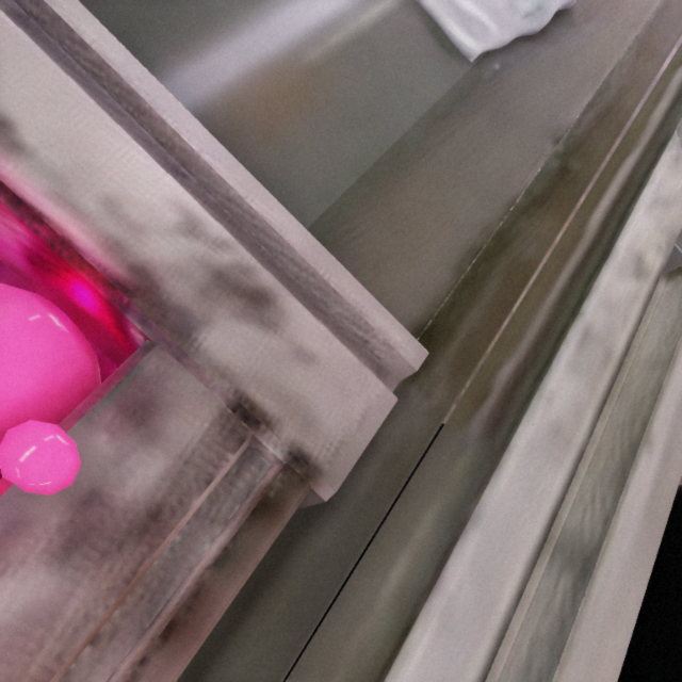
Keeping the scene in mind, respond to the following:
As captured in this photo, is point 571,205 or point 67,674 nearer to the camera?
point 67,674

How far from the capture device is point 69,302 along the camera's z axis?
0.426 ft

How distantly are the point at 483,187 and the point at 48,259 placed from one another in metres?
0.154

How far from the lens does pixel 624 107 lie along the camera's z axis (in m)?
0.310

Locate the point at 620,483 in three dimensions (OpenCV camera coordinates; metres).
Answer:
(0.073, 0.037, 0.171)

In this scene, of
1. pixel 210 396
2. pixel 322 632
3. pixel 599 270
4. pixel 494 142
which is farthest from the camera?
pixel 494 142

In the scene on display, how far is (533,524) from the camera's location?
150 mm

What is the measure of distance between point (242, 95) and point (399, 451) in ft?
0.363

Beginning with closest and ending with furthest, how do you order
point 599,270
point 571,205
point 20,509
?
point 20,509, point 599,270, point 571,205

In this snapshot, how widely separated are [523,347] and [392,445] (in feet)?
0.166

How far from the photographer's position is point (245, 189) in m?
0.141

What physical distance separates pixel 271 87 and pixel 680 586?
0.617ft

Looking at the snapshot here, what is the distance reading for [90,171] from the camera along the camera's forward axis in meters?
0.124

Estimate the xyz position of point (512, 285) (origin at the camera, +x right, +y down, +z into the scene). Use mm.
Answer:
(60, -19, 230)

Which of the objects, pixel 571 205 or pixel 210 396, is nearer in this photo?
pixel 210 396

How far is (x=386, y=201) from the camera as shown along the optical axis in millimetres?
204

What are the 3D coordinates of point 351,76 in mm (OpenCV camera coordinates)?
(3, -86, 215)

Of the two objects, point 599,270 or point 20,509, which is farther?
point 599,270

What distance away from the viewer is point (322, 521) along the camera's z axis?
0.165 meters

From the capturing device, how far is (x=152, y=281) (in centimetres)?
12.3

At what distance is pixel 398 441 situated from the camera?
0.605 ft

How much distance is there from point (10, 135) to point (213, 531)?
0.081 m

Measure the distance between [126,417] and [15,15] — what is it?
87mm
